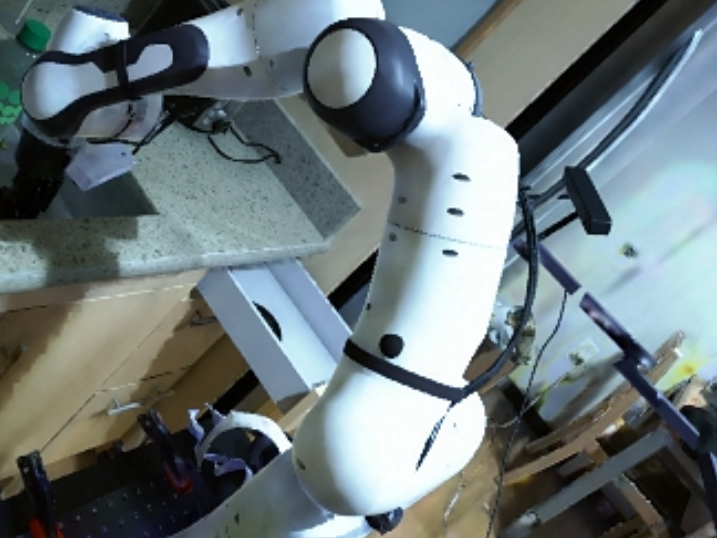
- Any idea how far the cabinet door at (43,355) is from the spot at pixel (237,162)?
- about 1.8 feet
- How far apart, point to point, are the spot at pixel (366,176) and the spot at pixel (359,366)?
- about 3.0 feet
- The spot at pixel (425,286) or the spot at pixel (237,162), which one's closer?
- the spot at pixel (425,286)
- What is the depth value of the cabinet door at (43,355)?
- about 4.0 feet
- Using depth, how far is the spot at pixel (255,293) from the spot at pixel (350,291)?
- about 0.7 feet
